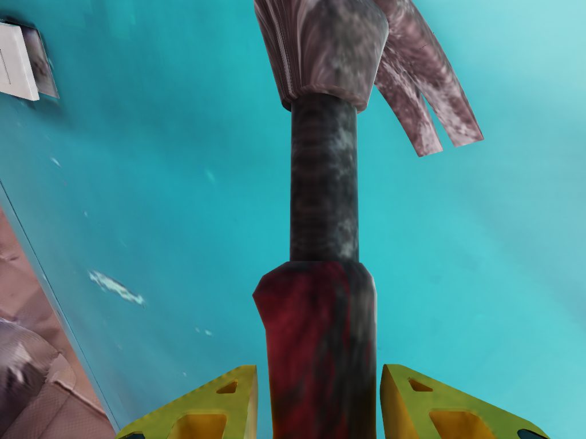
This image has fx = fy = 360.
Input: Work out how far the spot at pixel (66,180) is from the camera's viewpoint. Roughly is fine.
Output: approx. 17 inches
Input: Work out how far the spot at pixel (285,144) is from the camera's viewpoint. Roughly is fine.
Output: approx. 10 inches
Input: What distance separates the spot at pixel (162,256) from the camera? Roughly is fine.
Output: approx. 17 inches
